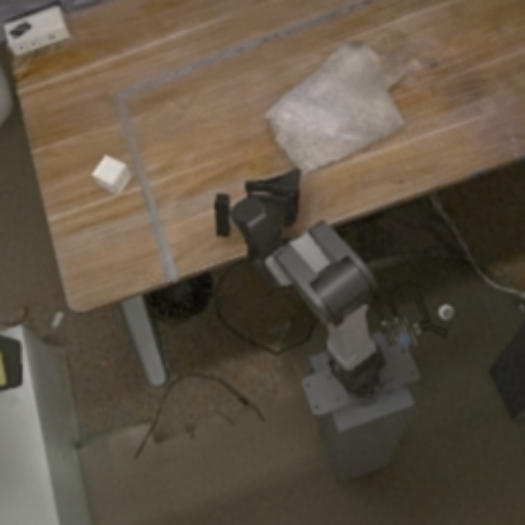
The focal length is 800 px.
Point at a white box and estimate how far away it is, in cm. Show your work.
Pixel: (21, 35)
Edges: (8, 40), (65, 21)
Size in pixels = √((65 - 8)² + (40 - 21)²) = 60 px
Real size ≈ 14.0 cm
Distance = focal length × real size / size in pixels = 800 × 14.0 / 60 = 186.7 cm
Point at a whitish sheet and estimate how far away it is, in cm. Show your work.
Pixel: (348, 90)
Edges: (289, 157), (400, 61)
Size in pixels = √((400 - 289)² + (157 - 61)²) = 147 px
Real size ≈ 32.3 cm
Distance = focal length × real size / size in pixels = 800 × 32.3 / 147 = 175.8 cm
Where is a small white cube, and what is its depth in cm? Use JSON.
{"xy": [111, 180], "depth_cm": 165.1}
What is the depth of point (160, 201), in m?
1.67
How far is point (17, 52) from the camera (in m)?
1.89
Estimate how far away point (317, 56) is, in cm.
175.6
